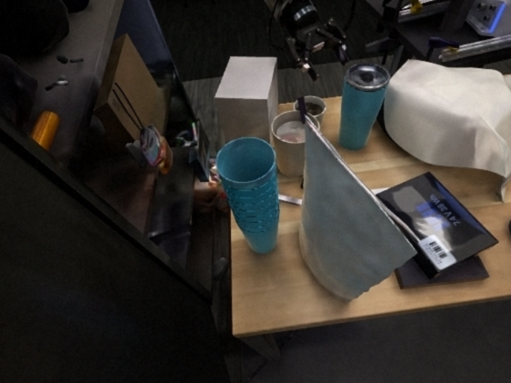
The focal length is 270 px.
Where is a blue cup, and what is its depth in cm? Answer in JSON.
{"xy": [250, 167], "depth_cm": 41.6}
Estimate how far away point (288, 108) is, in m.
0.776
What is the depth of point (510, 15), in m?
0.819
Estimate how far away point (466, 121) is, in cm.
50.9
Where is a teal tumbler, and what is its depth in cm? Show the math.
Pixel: (361, 113)
Endpoints: (341, 109), (378, 114)
Size in the image = √((378 - 341)² + (114 - 109)²) = 37 px
True size ≈ 7.9 cm
Distance from the camera = focal length × true size / size in the image = 270 × 7.9 / 37 = 57.6 cm
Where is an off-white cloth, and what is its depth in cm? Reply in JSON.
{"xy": [434, 115], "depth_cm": 53.9}
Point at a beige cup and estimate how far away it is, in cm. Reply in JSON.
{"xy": [290, 161], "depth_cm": 58.6}
